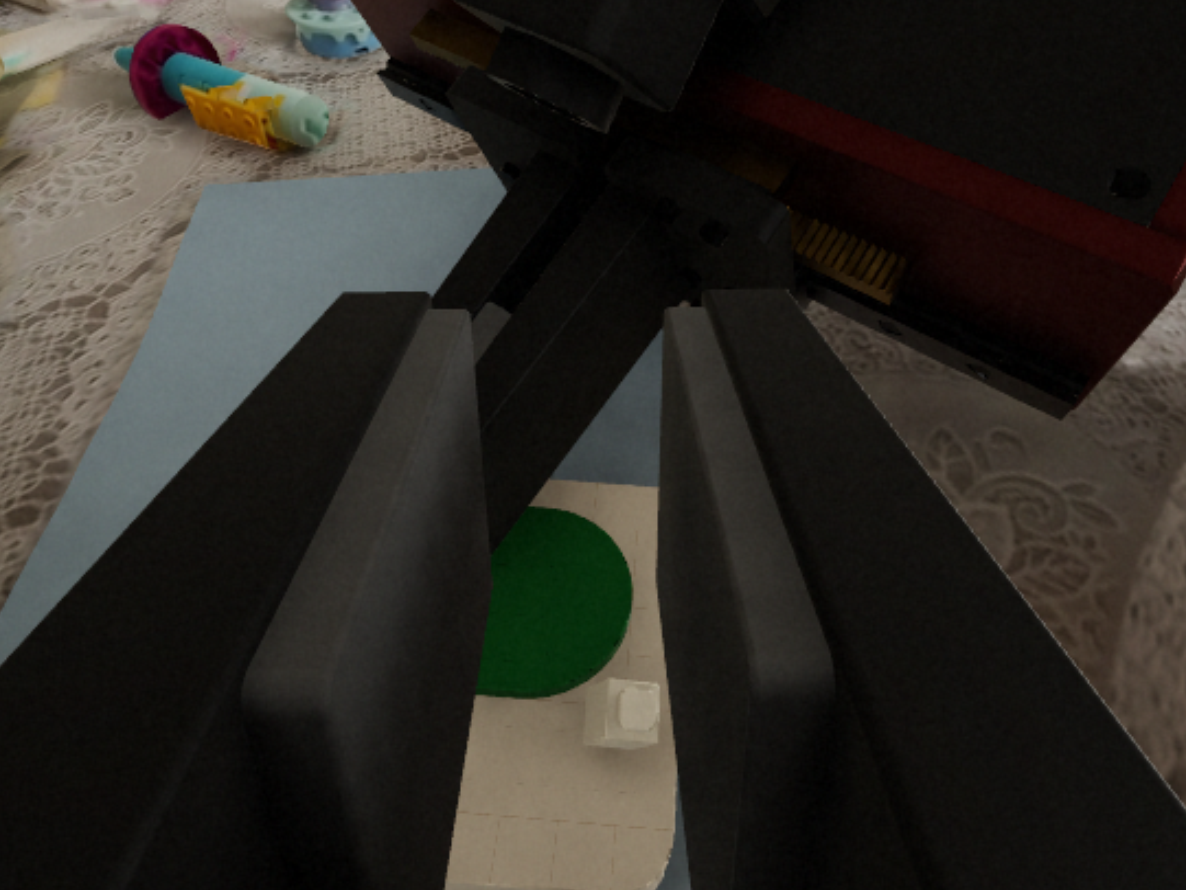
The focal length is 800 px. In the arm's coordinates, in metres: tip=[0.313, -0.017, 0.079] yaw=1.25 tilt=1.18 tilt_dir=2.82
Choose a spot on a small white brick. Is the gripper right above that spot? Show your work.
Small white brick: pixel (617, 711)
Spot straight below the gripper: (583, 734)
Offset right in the image ≈ 0.004 m
Offset up in the image ≈ -0.001 m
Image right, in the arm's axes = (cos(yaw), sin(yaw)) = (cos(1.25), sin(1.25)) = (0.315, 0.949)
Image up, in the arm's axes = (-sin(yaw), cos(yaw)) = (-0.949, 0.315)
Move = offset right · image right + offset up · image up = 0.004 · (0.315, 0.949) + (-0.001) · (-0.949, 0.315) = (0.002, 0.003) m
New position = tip + move = (0.313, -0.017) + (0.002, 0.003) = (0.315, -0.014) m
Distance to move = √(0.002² + 0.003²) = 0.004 m
Lined up (within 0.02 m)? 0.004 < 0.02, so yes
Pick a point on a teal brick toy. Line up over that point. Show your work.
Teal brick toy: pixel (286, 112)
Spot straight below the gripper: (583, 734)
Offset right in the image ≈ -0.088 m
Offset up in the image ≈ 0.178 m
Image right, in the arm's axes = (cos(yaw), sin(yaw)) = (cos(1.25), sin(1.25)) = (0.315, 0.949)
Image up, in the arm's axes = (-sin(yaw), cos(yaw)) = (-0.949, 0.315)
Move = offset right · image right + offset up · image up = -0.088 · (0.315, 0.949) + 0.178 · (-0.949, 0.315) = (-0.197, -0.027) m
New position = tip + move = (0.313, -0.017) + (-0.197, -0.027) = (0.116, -0.044) m
Distance to move = √((-0.197)² + (-0.027)²) = 0.199 m
Lined up to begin with (within 0.02 m)? 0.199 ≥ 0.02, so no
